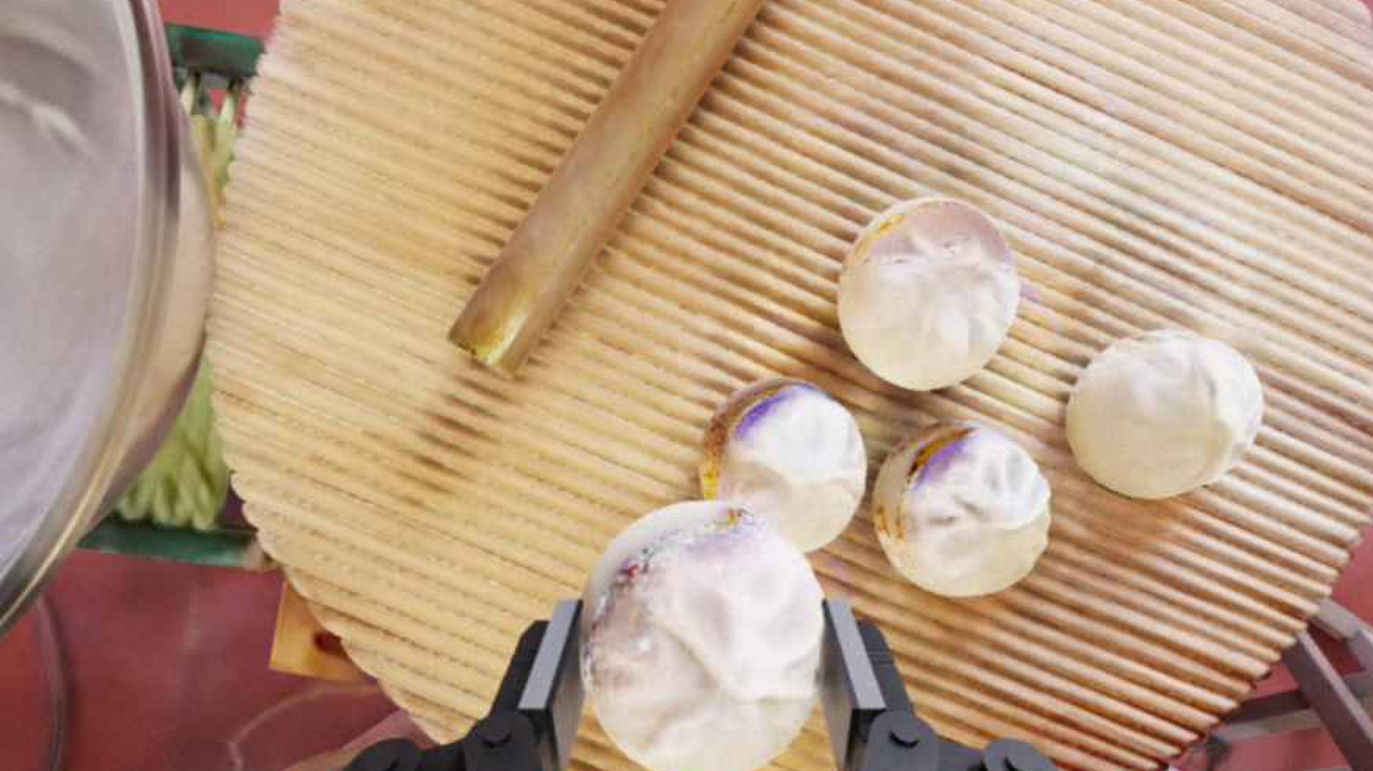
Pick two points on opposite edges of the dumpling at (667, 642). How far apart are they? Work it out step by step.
True size ~ 5.4 cm
Edges: (580, 642), (824, 642)
Size in pixels = 824 - 580 = 244 px
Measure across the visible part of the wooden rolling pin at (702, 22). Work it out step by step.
True size ~ 2.8 cm
Edges: (668, 0), (735, 44)
Size in pixels = sqrt((735 - 668)**2 + (44 - 0)**2) = 80 px
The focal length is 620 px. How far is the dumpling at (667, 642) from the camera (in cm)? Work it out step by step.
Distance from the camera = focal length * true size / size in pixels = 620 * 5.4 / 244 = 13.7 cm
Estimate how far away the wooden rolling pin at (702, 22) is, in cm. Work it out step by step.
Distance from the camera = focal length * true size / size in pixels = 620 * 2.8 / 80 = 21.7 cm
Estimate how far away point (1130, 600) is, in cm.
25.1
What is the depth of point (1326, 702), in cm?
43.5
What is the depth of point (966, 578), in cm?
21.1
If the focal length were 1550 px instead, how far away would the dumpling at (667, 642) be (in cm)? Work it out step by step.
Distance from the camera = focal length * true size / size in pixels = 1550 * 5.4 / 244 = 34.3 cm
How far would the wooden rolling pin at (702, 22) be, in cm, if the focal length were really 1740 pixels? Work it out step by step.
Distance from the camera = focal length * true size / size in pixels = 1740 * 2.8 / 80 = 60.9 cm
